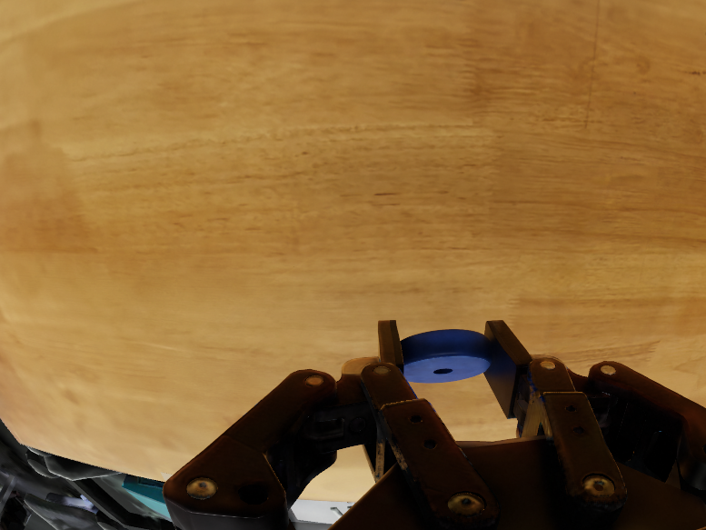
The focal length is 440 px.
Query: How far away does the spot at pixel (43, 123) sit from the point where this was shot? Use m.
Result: 0.218
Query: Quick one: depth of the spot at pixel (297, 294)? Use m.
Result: 0.272
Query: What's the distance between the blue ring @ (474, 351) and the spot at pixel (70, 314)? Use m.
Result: 0.310
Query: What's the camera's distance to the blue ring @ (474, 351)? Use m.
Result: 0.144
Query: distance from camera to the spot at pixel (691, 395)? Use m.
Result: 0.313
